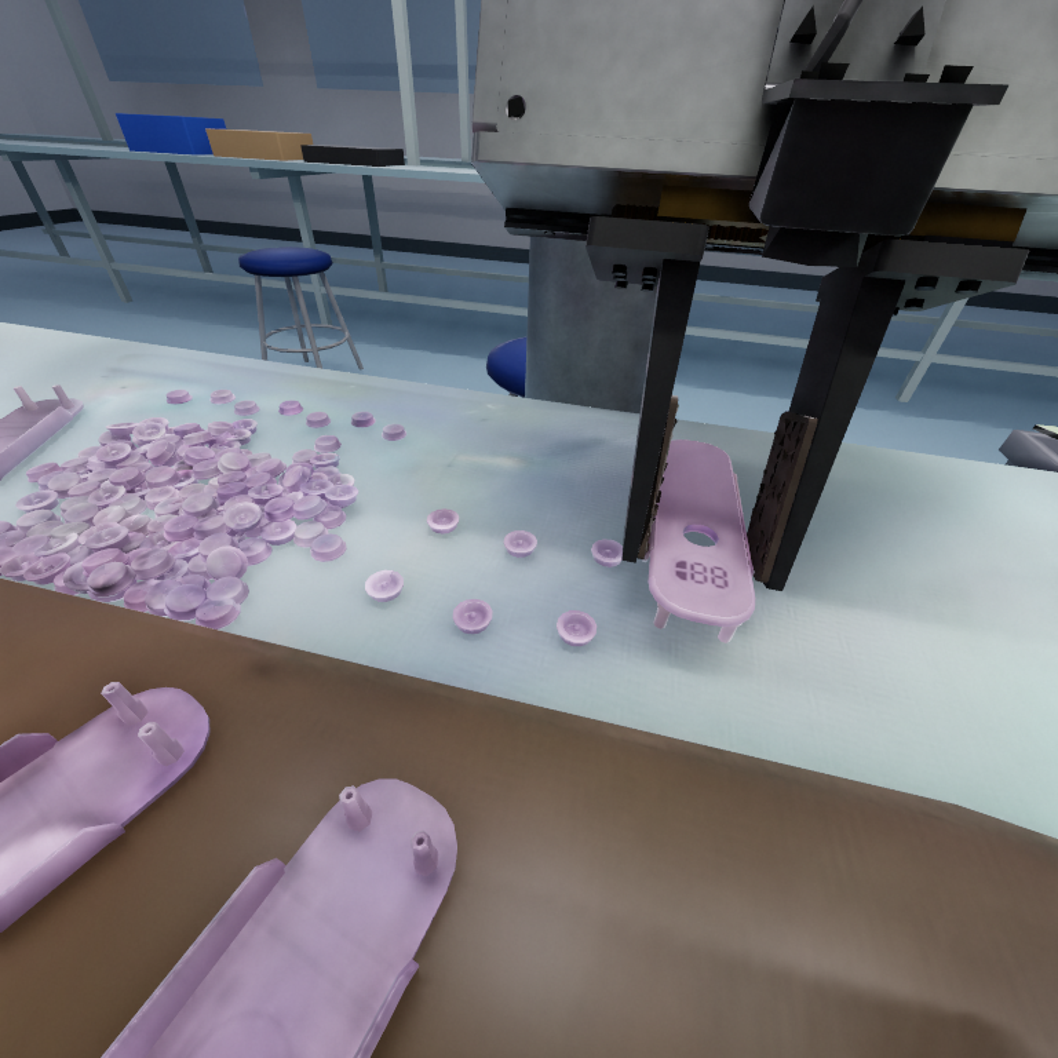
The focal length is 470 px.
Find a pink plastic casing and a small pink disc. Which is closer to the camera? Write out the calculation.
Pink plastic casing: at (251, 971), depth ≈ 7.4 cm
Small pink disc: at (575, 627), depth ≈ 13.6 cm
Depths: 7.4 < 13.6
Closer: pink plastic casing
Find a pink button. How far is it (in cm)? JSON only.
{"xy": [160, 546], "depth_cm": 15.6}
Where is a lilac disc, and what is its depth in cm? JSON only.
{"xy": [232, 568], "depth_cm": 14.5}
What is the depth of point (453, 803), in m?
0.10
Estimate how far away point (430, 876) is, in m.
0.08
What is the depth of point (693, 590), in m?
0.12
